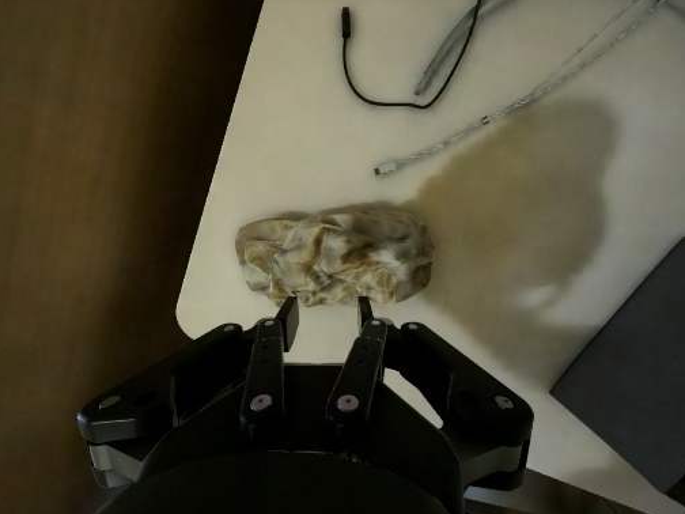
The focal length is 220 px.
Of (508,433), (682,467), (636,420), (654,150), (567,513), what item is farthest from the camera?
(567,513)

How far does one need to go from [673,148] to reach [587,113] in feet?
0.393

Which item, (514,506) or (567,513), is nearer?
(567,513)

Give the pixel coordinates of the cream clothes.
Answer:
(382, 259)

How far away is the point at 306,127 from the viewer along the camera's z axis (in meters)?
0.280

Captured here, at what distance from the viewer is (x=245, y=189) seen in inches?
11.70

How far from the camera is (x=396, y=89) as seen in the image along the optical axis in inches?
10.56

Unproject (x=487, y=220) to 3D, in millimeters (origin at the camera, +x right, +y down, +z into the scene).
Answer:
(195, -49, 296)

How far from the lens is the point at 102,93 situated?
0.216 meters

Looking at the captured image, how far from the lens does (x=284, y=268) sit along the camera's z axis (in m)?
0.267

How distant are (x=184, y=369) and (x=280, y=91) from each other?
310 mm

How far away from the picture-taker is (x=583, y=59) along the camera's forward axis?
0.841 feet

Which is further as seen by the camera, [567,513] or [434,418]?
[567,513]

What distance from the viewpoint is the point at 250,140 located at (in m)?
0.285

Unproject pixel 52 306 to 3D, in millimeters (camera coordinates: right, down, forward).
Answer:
(-324, 55, 249)

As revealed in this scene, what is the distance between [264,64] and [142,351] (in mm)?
532

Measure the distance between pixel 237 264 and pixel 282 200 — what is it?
0.371ft

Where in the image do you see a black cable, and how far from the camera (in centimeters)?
[344, 14], 24.7 centimeters

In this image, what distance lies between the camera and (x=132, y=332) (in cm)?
38.4
